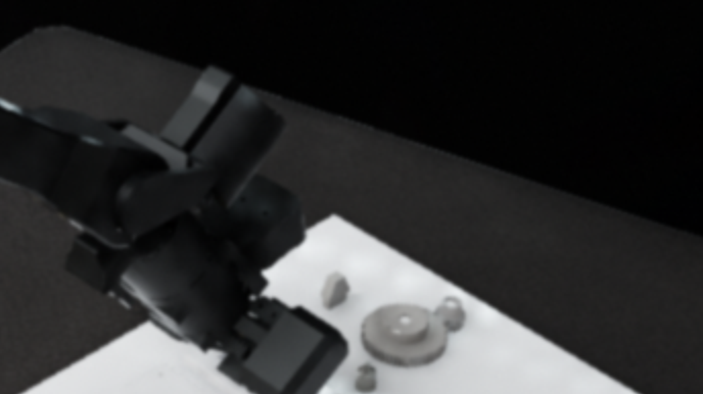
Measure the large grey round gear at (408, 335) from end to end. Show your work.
True span ≈ 6.2 cm
Edges: (361, 335), (447, 335)
Span in pixels = 447 - 361 = 86 px
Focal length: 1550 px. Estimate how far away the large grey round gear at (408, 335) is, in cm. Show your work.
Depth = focal length * true span / span in pixels = 1550 * 6.2 / 86 = 111.7 cm
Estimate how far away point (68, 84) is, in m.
1.405
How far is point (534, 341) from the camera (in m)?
1.129
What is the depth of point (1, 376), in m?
1.098
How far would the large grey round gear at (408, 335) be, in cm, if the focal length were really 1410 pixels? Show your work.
Depth = focal length * true span / span in pixels = 1410 * 6.2 / 86 = 101.7 cm
